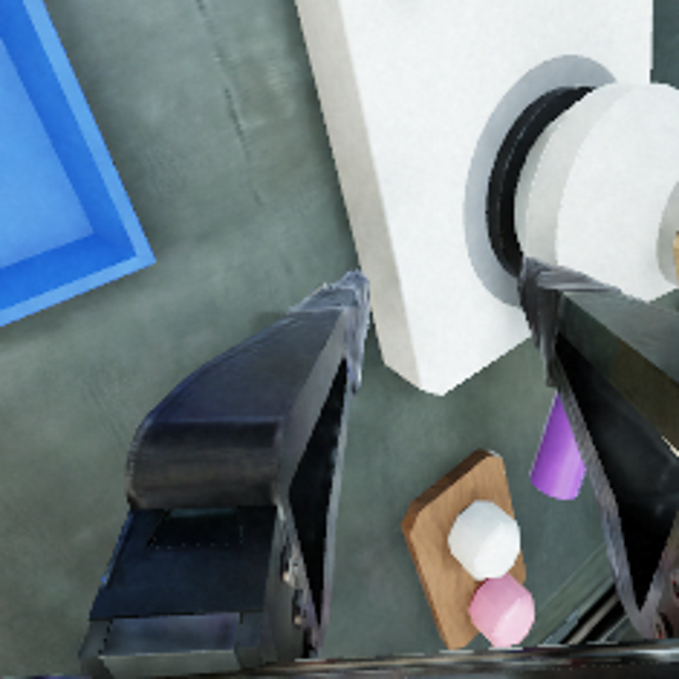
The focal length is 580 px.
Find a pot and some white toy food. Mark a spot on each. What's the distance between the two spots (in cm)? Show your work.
Pot: pixel (602, 209), depth ≈ 16.3 cm
White toy food: pixel (483, 553), depth ≈ 24.4 cm
Difference across the image ≈ 13.7 cm
Depth difference = 24.4 - 16.3 = 8.1 cm
Distance = √(difference across the image² + depth difference²) = √(13.7² + 8.1²) = 15.9 cm
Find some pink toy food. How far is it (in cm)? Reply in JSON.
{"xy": [498, 602], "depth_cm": 27.6}
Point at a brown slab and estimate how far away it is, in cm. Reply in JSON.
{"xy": [440, 582], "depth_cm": 27.1}
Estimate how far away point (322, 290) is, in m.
0.13
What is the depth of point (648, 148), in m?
0.16
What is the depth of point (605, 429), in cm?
11.2
